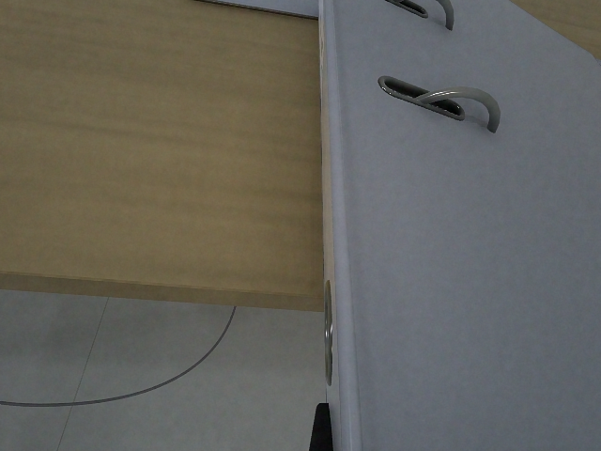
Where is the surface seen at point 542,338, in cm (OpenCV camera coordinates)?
(6.2, 2.9, 8.9)

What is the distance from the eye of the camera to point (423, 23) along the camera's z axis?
0.175 meters

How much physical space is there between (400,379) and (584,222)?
112 millimetres

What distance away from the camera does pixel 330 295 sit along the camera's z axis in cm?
9.7

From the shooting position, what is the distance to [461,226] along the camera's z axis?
101 millimetres

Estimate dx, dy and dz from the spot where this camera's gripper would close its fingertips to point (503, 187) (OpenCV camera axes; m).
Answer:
(0.061, -0.072, 0.013)

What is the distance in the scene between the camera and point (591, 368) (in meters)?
0.090

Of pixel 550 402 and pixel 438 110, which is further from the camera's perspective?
pixel 438 110

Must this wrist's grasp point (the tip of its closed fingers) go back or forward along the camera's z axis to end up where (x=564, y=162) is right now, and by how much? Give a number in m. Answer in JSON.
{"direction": "forward", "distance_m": 0.045}

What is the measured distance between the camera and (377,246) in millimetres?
86

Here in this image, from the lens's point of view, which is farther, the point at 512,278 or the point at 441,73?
the point at 441,73

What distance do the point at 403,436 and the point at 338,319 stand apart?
0.078 ft

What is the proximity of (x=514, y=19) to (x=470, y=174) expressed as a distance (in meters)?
0.224

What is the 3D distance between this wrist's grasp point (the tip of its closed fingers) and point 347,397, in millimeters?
53

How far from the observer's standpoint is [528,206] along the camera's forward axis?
121 mm

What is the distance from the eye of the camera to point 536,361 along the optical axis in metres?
0.084

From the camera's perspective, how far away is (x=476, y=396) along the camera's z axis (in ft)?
0.240

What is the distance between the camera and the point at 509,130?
148 millimetres

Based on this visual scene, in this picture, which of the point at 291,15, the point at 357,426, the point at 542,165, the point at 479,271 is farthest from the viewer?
the point at 291,15

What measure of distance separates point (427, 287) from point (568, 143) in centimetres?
14.1

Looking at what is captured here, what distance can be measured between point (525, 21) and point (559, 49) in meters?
0.035

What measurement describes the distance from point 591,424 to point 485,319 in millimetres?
32

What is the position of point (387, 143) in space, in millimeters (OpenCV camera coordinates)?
(28, -26, 110)

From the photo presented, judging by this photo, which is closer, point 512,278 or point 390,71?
point 512,278

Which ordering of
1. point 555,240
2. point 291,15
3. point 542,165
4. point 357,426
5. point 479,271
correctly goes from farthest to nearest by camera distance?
1. point 291,15
2. point 542,165
3. point 555,240
4. point 479,271
5. point 357,426

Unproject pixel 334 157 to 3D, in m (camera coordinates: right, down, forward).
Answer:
(0.010, -0.019, 0.097)
